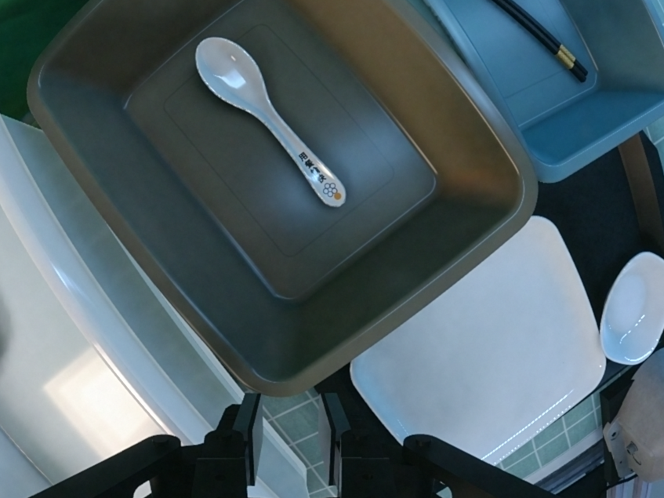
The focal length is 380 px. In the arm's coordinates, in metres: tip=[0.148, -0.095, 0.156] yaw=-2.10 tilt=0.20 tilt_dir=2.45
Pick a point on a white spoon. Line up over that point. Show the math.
White spoon: pixel (232, 84)
Where the gripper would land: (296, 294)
Offset right in the picture: about -0.052 m
Offset up in the picture: about 0.169 m
Picture right, in the arm's axes = (cos(yaw), sin(yaw)) = (cos(-2.10), sin(-2.10)) = (-0.505, -0.863)
Picture up, in the arm's axes = (-sin(yaw), cos(yaw)) = (0.863, -0.505)
Move = offset right * picture right + offset up * picture up = -0.052 * (-0.505, -0.863) + 0.169 * (0.863, -0.505) = (0.172, -0.040) m
Target = tip + move = (0.148, -0.095) + (0.172, -0.040) = (0.320, -0.135) m
Distance to move = sqrt(0.172^2 + (-0.040)^2) = 0.177 m
Already lined up (within 0.02 m)? 0.177 >= 0.02, so no
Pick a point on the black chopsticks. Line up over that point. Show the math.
Black chopsticks: pixel (510, 12)
Where the gripper would land: (296, 294)
Offset right in the picture: about 0.188 m
Offset up in the picture: about 0.264 m
Picture right, in the arm's axes = (cos(yaw), sin(yaw)) = (cos(-2.10), sin(-2.10)) = (-0.505, -0.863)
Picture up, in the arm's axes = (-sin(yaw), cos(yaw)) = (0.863, -0.505)
Move = offset right * picture right + offset up * picture up = 0.188 * (-0.505, -0.863) + 0.264 * (0.863, -0.505) = (0.133, -0.296) m
Target = tip + move = (0.148, -0.095) + (0.133, -0.296) = (0.281, -0.391) m
Distance to move = sqrt(0.133^2 + (-0.296)^2) = 0.325 m
Already lined up (within 0.02 m)? 0.325 >= 0.02, so no
